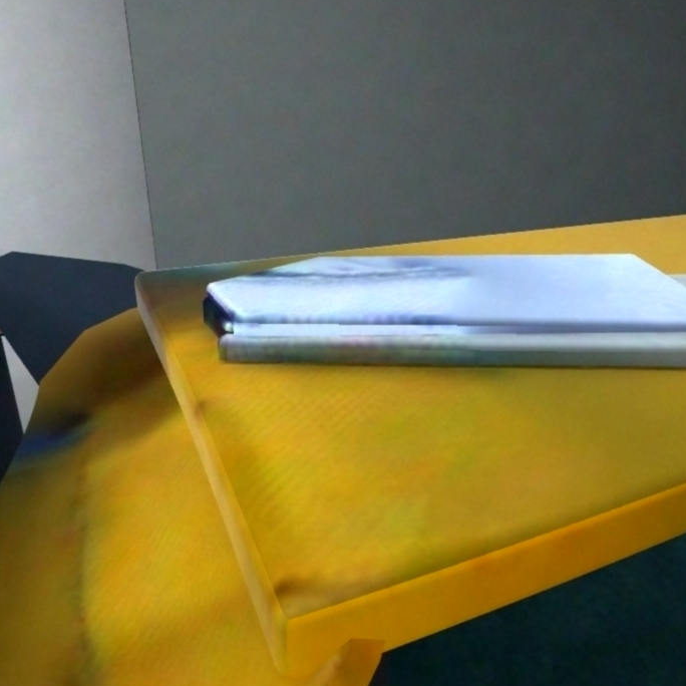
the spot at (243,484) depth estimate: 370 mm
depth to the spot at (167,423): 570 mm
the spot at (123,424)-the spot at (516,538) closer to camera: the spot at (516,538)
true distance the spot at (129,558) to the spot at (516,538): 239 mm
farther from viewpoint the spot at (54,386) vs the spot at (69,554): the spot at (54,386)
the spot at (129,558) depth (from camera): 411 mm
